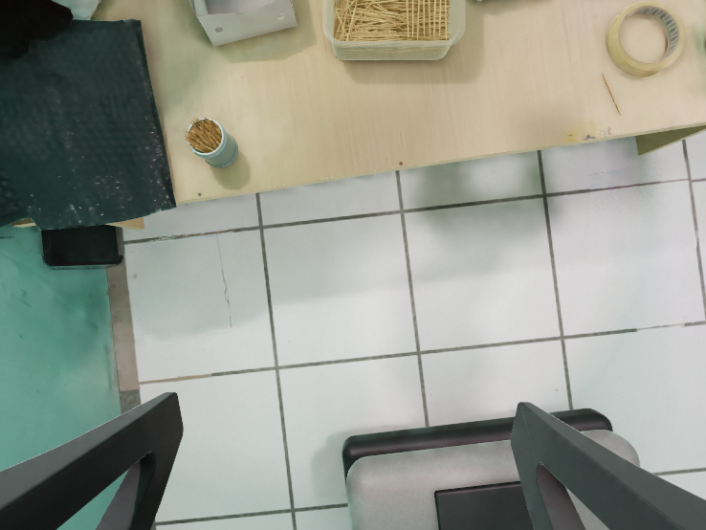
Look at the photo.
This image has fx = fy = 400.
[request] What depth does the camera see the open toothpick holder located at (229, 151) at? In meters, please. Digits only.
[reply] 0.51
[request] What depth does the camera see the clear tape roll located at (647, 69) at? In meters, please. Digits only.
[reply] 0.52
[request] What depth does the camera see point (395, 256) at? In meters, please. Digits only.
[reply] 0.82
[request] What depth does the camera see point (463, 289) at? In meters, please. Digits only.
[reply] 0.82
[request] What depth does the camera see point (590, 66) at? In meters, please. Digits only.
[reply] 0.54
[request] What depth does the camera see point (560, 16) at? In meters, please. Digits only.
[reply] 0.54
